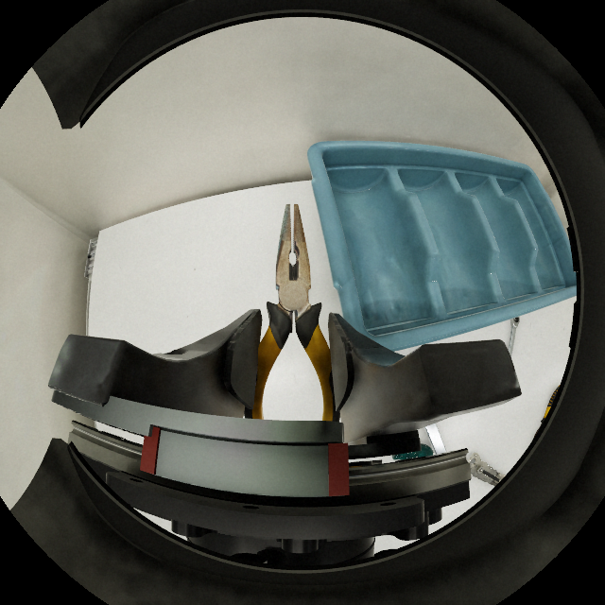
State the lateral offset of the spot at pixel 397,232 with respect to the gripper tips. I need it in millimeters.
right by 150 mm
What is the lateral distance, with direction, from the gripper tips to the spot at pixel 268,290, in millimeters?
left by 43 mm
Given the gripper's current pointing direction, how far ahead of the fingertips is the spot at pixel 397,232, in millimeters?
around 212 mm
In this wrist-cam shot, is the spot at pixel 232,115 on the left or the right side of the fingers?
left
